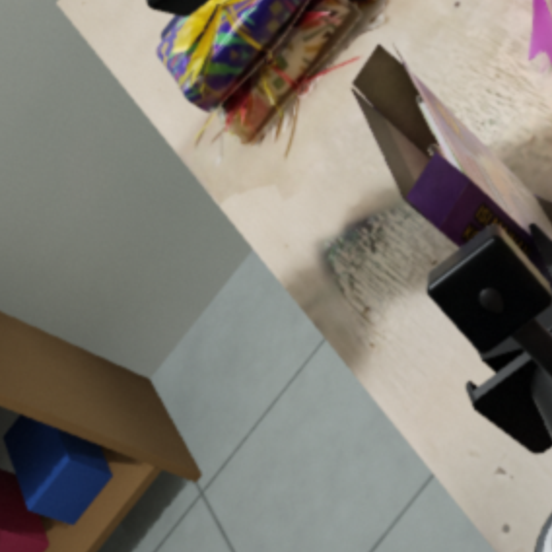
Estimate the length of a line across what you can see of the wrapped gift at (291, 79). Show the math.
True size ≈ 15.0 cm
Endpoints: (243, 140), (351, 3)
Size in pixels = √((351 - 243)² + (140 - 3)²) = 174 px
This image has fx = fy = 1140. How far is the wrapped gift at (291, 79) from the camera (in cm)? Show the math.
Depth = focal length · true size / size in pixels = 1140 · 15.0 / 174 = 98.3 cm
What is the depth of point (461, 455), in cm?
69.2
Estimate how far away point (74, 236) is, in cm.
211.0
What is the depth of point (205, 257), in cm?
227.2
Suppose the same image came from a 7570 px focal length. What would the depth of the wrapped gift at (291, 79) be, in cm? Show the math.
Depth = focal length · true size / size in pixels = 7570 · 15.0 / 174 = 652.6 cm
